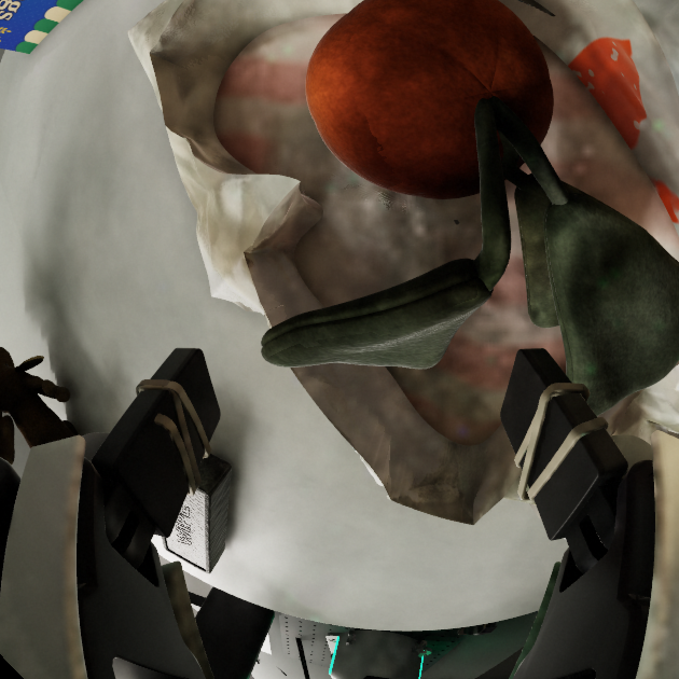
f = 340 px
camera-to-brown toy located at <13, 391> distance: 6.8in
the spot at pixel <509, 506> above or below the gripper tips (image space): Below
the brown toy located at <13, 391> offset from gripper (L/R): 11.8in left
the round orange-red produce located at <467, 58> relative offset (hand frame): 1.0in right; 3.0in up; 0.4in forward
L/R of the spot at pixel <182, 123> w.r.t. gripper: Left
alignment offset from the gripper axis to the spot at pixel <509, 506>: 3.6in right; 5.3in down
